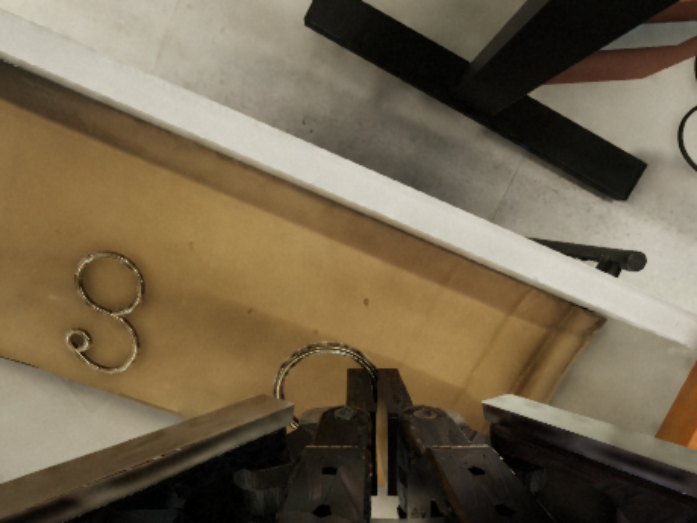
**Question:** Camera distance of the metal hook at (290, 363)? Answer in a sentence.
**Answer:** The camera is separated from the metal hook at (290, 363) by 12.8cm.

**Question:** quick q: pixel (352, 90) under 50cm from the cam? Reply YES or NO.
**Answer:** NO

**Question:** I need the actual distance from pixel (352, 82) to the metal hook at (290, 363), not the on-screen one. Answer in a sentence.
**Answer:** The metal hook at (290, 363) lies at a distance from pixel (352, 82) of about 63.6cm.

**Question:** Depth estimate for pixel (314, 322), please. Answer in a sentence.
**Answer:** Pixel (314, 322) appears at a camera distance of 22.0cm.

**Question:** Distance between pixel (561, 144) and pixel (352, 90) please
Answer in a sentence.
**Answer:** The estimated distance from pixel (352, 90) to pixel (561, 144) is 35.7cm.

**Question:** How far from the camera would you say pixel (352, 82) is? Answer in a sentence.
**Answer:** From the lens, pixel (352, 82) is about 67.4cm away.

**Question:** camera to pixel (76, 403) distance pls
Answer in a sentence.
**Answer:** In this image, the depth of pixel (76, 403) is roughly 21.7cm.

